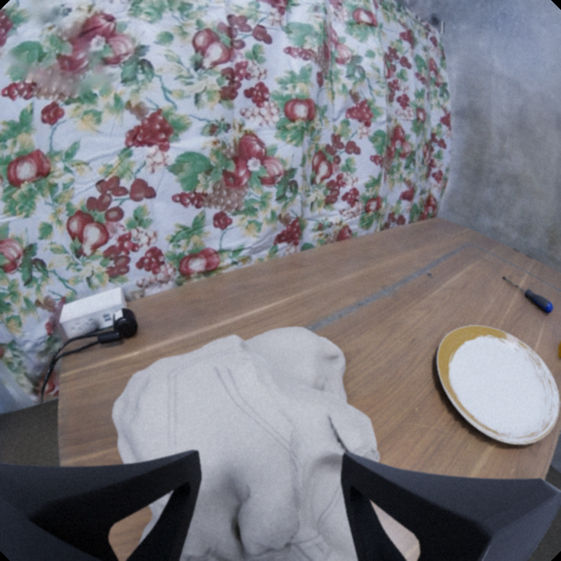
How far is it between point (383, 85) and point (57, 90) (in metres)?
0.818

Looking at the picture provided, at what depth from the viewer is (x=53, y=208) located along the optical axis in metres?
0.363

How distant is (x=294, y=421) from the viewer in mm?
179

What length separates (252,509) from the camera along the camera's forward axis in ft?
0.361

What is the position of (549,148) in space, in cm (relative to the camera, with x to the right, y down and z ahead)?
(103.8, -51.0, 56.9)

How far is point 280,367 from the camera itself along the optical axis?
26.2 cm

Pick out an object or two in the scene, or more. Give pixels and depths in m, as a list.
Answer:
- white plate [516, 400]: 0.282 m
- white box [118, 316]: 0.407 m

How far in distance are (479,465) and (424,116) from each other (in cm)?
107.4

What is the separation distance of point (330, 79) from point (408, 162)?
454 mm

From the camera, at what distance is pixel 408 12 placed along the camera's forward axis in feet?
1.756

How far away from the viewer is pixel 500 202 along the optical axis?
2.782 ft

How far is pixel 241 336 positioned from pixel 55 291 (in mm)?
412

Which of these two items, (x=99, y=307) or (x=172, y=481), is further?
(x=99, y=307)

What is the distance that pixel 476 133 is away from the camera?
32.72 inches

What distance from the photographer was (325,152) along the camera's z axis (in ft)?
2.175

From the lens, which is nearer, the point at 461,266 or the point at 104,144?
the point at 104,144

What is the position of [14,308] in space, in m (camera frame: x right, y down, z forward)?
(-0.533, 0.055, 0.348)
